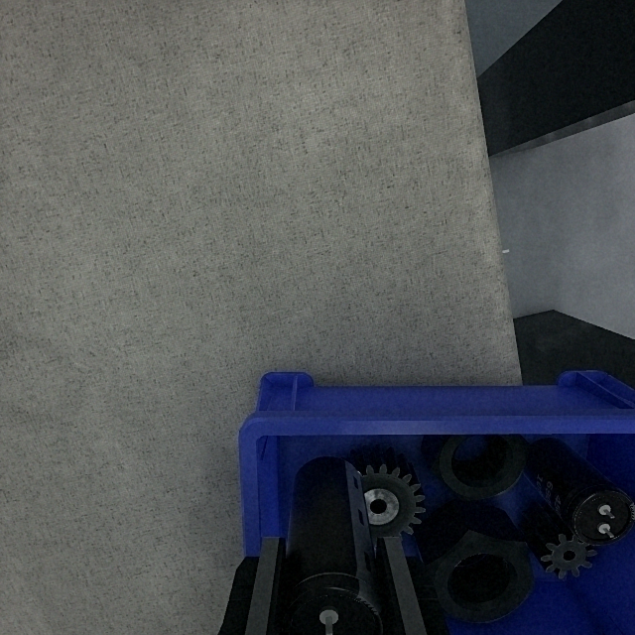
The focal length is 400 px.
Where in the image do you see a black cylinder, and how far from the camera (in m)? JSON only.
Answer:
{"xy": [322, 502], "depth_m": 0.141}

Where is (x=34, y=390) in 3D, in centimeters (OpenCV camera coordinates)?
(-15.9, 4.1, 22.7)

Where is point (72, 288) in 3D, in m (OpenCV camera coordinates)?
(-0.129, -0.015, 0.214)

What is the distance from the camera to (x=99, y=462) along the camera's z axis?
0.24 m

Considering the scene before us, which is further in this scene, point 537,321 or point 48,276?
point 537,321

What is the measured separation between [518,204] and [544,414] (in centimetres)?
84.4

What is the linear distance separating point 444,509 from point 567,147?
906 mm

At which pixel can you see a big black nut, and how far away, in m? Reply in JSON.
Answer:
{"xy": [451, 544], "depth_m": 0.212}

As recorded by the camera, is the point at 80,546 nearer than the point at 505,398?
No

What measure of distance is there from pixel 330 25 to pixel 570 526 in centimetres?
25.7

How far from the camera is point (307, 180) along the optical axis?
20.1 cm

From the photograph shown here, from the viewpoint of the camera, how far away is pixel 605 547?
21.8cm

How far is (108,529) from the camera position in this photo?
0.25 metres

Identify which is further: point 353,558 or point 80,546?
point 80,546

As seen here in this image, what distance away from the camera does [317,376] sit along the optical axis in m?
0.23

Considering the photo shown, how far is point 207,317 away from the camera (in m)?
0.22

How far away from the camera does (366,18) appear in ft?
0.61

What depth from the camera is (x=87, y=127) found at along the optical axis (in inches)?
7.70

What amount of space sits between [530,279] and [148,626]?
3.062 feet
